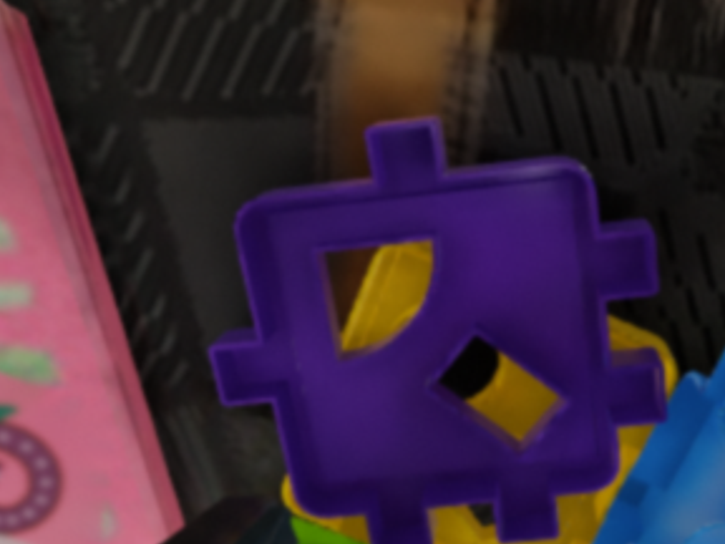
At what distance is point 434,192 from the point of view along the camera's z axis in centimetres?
22.2

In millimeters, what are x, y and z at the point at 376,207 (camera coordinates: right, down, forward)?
(5, -17, 225)

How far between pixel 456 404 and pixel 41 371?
0.375 feet

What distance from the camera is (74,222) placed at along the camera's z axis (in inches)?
9.51

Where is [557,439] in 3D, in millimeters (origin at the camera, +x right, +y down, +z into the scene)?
(57, 49, 233)

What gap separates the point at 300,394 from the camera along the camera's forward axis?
246 mm

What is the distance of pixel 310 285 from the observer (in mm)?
235

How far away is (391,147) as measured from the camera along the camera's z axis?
0.729ft

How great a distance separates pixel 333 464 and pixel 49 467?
0.079 metres

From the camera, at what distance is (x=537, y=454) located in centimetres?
23.5

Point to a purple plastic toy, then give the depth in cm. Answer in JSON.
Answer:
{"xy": [333, 421], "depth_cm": 24.4}

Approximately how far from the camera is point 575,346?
0.737 ft

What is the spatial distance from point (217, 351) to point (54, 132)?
0.247ft

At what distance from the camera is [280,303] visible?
239 mm
